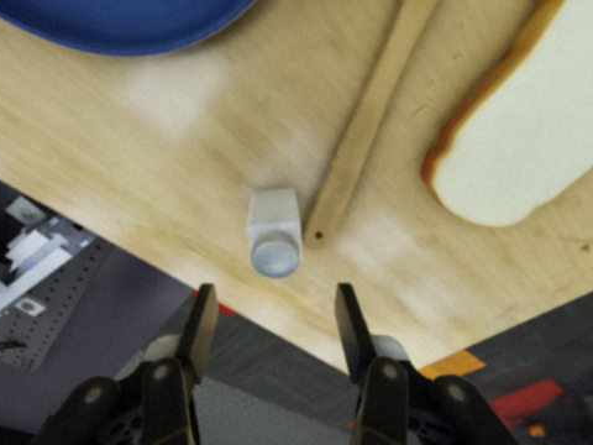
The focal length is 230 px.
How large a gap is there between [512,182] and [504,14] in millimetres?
105

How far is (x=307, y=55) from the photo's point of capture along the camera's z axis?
14.8 cm

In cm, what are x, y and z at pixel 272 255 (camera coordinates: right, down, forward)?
(-1.6, 2.0, 13.9)

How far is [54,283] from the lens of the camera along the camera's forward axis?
0.317 metres

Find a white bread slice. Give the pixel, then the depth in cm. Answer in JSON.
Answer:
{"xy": [535, 114], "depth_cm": 16.0}

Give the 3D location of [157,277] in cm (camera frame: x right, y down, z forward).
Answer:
(-21.8, 8.6, 34.2)

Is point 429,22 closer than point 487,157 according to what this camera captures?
Yes

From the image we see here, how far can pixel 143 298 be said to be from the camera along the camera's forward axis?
1.187 feet

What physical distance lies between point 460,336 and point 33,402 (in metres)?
0.896

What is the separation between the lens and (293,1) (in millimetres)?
135

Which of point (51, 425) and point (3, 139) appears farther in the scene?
point (3, 139)

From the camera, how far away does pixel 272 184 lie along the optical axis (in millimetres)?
190

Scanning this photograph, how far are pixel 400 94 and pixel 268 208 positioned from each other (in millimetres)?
118

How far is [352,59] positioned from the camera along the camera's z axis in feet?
0.498

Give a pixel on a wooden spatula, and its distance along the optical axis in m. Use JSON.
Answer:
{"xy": [395, 45], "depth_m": 0.144}

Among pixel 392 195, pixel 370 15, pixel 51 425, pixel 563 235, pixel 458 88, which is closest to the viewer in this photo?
pixel 51 425

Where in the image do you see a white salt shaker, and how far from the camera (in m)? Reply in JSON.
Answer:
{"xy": [264, 211], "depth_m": 0.159}

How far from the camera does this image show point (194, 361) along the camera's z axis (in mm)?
86

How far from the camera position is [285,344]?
167.6cm

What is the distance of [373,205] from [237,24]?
0.160 meters
